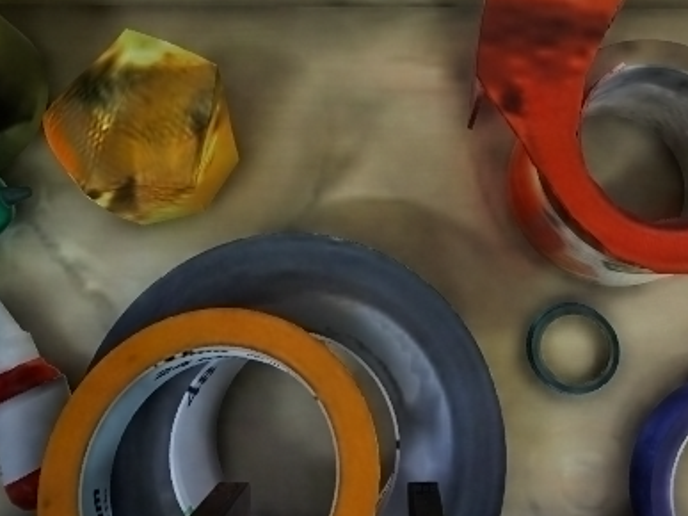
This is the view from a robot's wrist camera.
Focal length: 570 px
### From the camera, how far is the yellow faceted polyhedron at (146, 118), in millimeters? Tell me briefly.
221 millimeters from the camera.

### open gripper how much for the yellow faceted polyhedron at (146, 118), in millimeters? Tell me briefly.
Just about 70 millimeters.

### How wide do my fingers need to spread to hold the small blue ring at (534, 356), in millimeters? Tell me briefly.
Probably around 39 millimeters.

